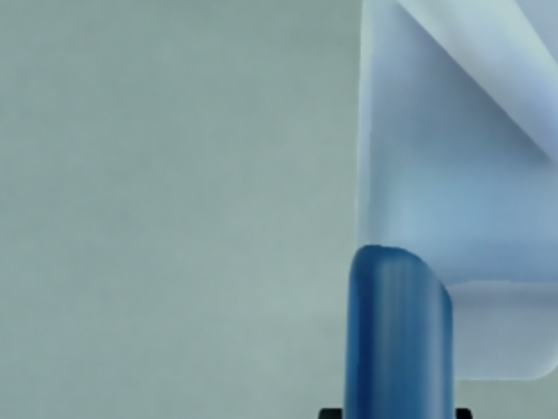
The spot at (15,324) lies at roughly 0.283 meters from the camera.
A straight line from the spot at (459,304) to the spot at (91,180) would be 0.198 meters long.
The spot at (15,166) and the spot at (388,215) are 0.209 meters apart.
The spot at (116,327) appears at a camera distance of 0.280 meters.
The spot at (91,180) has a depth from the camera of 0.308 meters.
